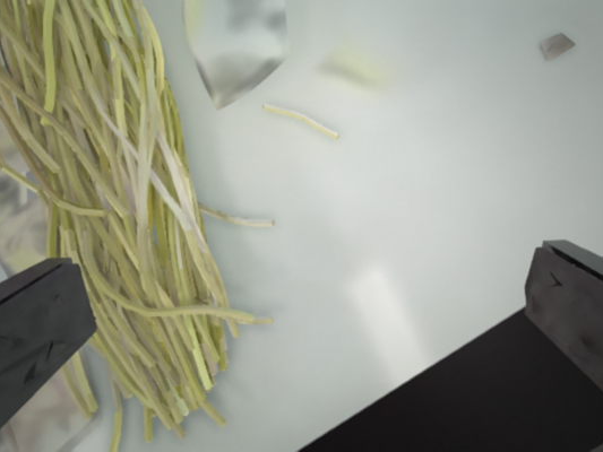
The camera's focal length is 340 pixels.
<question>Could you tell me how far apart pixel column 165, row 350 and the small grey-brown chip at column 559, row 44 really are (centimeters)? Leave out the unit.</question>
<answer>35.7</answer>
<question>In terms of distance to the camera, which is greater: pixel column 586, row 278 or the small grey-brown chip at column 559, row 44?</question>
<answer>small grey-brown chip at column 559, row 44</answer>
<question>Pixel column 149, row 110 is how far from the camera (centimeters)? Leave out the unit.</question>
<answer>21.7</answer>
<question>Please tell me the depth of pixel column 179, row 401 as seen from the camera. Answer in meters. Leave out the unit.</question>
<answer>0.218</answer>
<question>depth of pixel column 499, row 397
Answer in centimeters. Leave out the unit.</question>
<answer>89.8</answer>
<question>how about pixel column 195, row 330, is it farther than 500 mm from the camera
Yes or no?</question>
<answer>no</answer>
